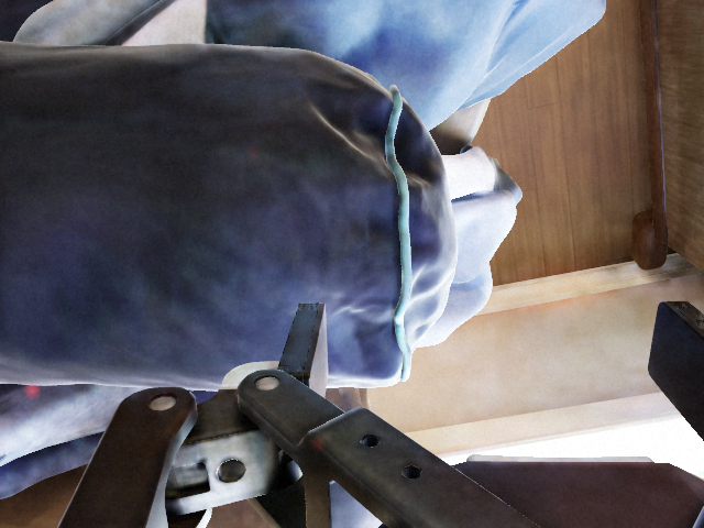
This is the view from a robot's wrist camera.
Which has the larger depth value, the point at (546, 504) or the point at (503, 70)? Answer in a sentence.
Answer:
Ranking the point at (546, 504) and the point at (503, 70) by depth, the farther comes out as the point at (503, 70).
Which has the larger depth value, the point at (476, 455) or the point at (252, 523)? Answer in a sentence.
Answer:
Ranking the point at (476, 455) and the point at (252, 523) by depth, the farther comes out as the point at (252, 523).
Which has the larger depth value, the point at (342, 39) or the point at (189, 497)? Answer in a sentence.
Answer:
Ranking the point at (342, 39) and the point at (189, 497) by depth, the farther comes out as the point at (342, 39).
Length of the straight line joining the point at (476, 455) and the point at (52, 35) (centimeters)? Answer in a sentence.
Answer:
The point at (476, 455) and the point at (52, 35) are 36.7 cm apart.
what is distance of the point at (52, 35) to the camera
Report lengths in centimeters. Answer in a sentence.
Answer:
From where the picture was taken, the point at (52, 35) is about 35.4 cm away.
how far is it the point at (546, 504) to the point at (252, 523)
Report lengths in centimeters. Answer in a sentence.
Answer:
Measured point to point, the point at (546, 504) and the point at (252, 523) are 28.7 cm apart.
